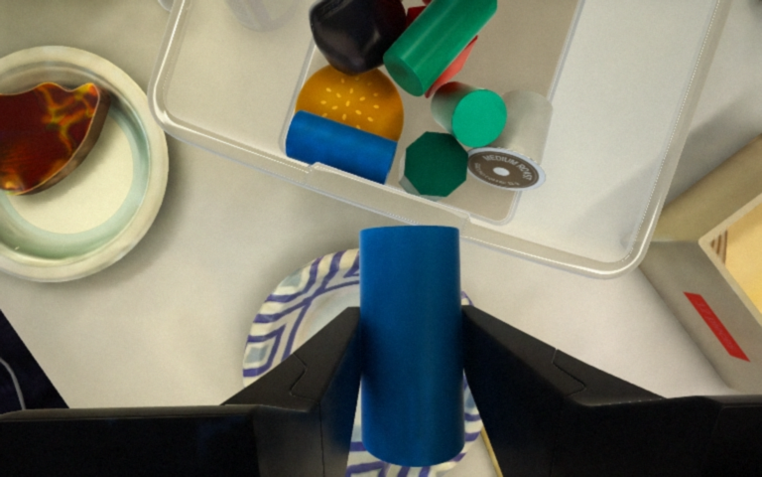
Measured from the camera, the closer of the blue cylinder at (418, 300) and the green eight sided block at (437, 170) is the blue cylinder.
Measured from the camera, the closer of the toy steak and the green cylinder at (436, 34) is the green cylinder.
The span of the blue cylinder at (418, 300) from edge to edge is one inch.
In real life, the blue cylinder at (418, 300) is about two inches long.
